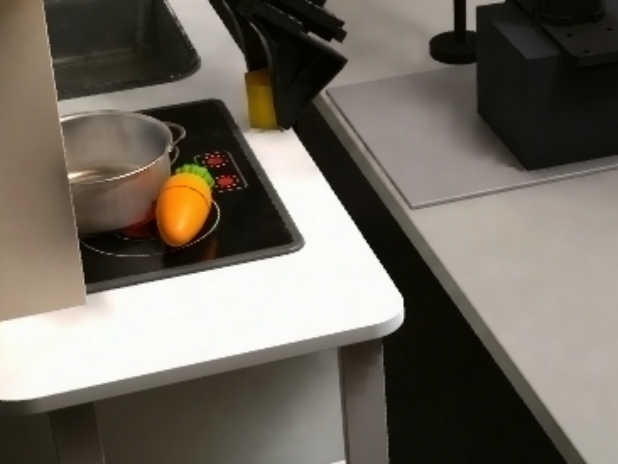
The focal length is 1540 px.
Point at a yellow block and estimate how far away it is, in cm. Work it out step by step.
Pixel: (255, 80)
Opposite edges: (254, 70), (265, 129)
Apparent span = sqrt((265 - 254)^2 + (129 - 70)^2) = 60 px
Real span: about 5.0 cm
Distance = focal length * real span / apparent span = 1540 * 5.0 / 60 = 128.3 cm
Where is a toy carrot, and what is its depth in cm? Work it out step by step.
Pixel: (183, 203)
Opposite edges: (157, 216), (207, 216)
Apparent span = 207 - 157 = 50 px
Real span: about 3.7 cm
Distance = focal length * real span / apparent span = 1540 * 3.7 / 50 = 114.0 cm
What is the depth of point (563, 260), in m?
1.339
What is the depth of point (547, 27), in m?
1.441
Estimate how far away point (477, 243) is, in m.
1.367
